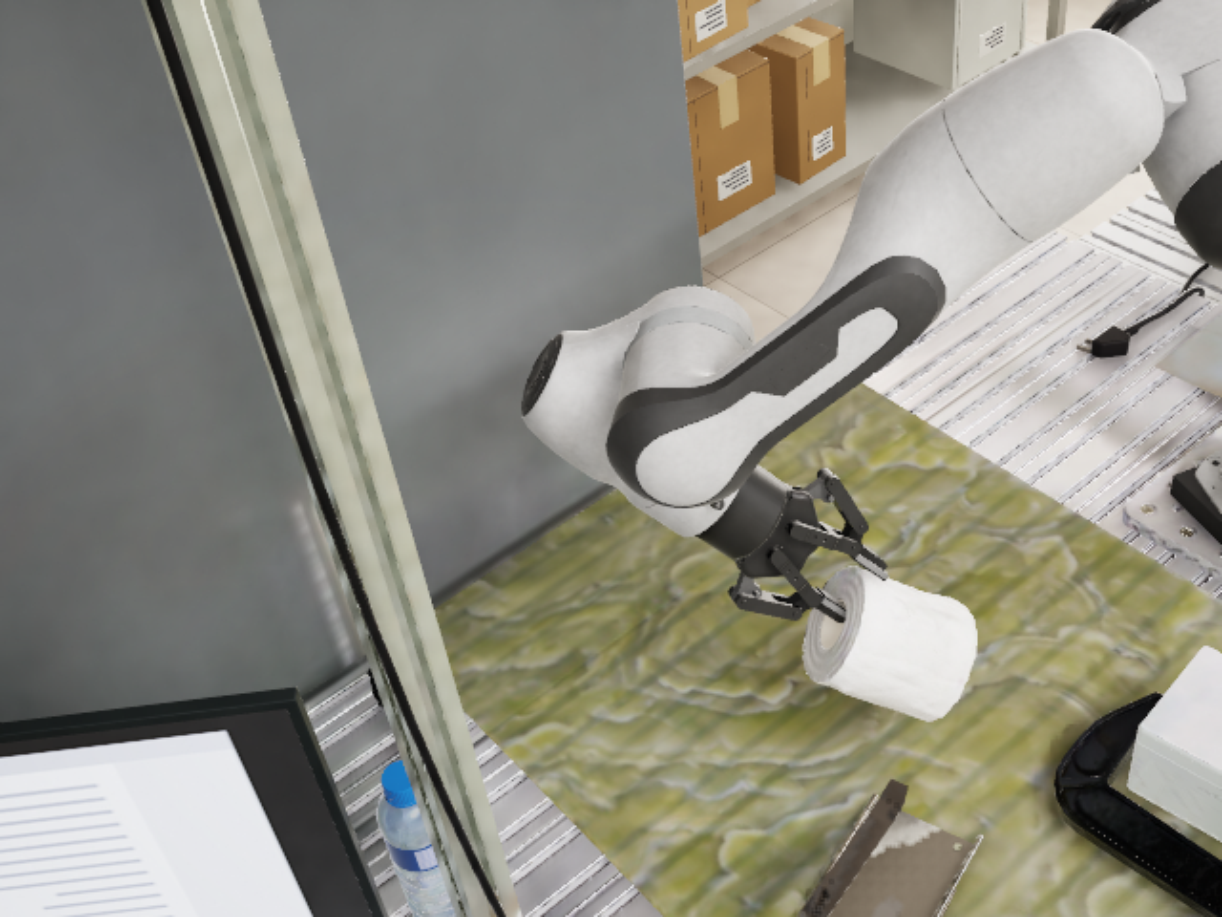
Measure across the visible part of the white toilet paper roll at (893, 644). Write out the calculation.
Actual span ≈ 14.4 cm
Edge pixels: (809, 616), (969, 670)
Span in pixels = √((969 − 809)² + (670 − 616)²) = 169 px
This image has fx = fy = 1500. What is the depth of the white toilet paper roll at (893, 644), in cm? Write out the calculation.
Distance from the camera = focal length × actual span / span in pixels = 1500 × 14.4 / 169 = 127.8 cm
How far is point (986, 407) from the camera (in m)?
1.64
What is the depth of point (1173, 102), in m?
0.92
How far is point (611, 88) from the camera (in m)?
1.34
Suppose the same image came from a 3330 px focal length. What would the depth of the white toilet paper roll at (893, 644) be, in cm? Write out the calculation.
Distance from the camera = focal length × actual span / span in pixels = 3330 × 14.4 / 169 = 283.7 cm
